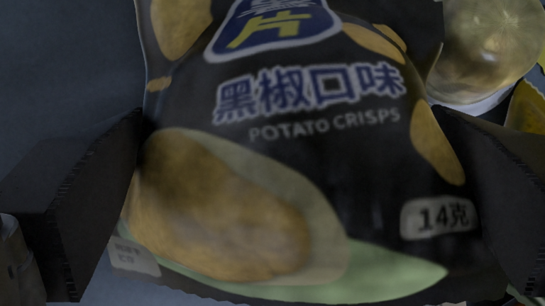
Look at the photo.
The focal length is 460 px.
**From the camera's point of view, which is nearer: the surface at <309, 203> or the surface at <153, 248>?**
the surface at <309, 203>

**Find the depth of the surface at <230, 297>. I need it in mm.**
116 mm

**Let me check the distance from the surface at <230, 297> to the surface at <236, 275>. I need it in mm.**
11 mm

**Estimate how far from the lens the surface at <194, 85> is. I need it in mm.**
104 mm

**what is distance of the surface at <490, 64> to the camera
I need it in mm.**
128 mm

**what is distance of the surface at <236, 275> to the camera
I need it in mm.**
108 mm

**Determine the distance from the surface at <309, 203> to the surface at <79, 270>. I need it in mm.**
46 mm

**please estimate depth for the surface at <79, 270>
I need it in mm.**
83 mm

